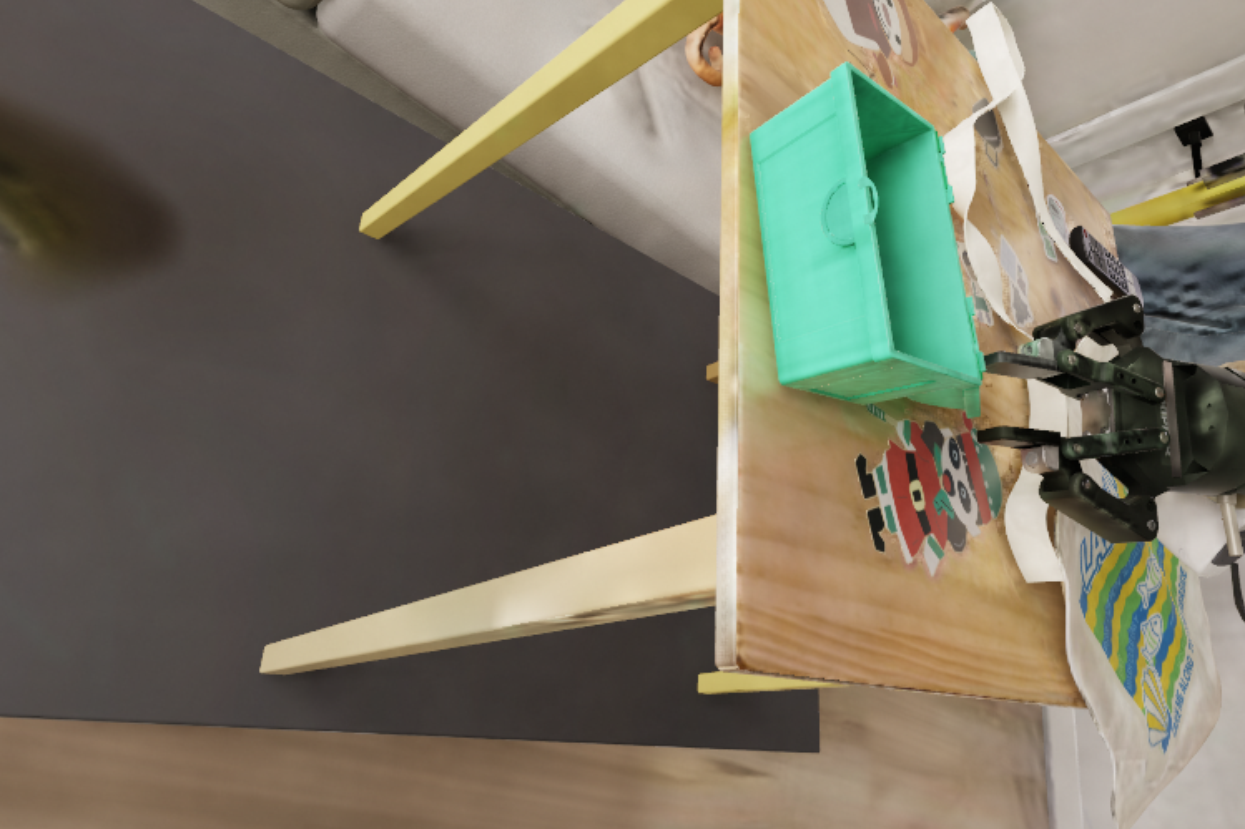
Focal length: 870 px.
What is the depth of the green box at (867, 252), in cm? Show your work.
True span ≈ 15.3 cm
Edge pixels: (844, 61), (885, 400)
Span in pixels = √((885 − 844)² + (400 − 61)²) = 341 px
Depth = focal length × true span ÷ span in pixels = 870 × 15.3 ÷ 341 = 39.0 cm
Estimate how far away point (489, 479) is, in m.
0.89
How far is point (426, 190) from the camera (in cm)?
77.8
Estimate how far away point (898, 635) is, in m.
0.41
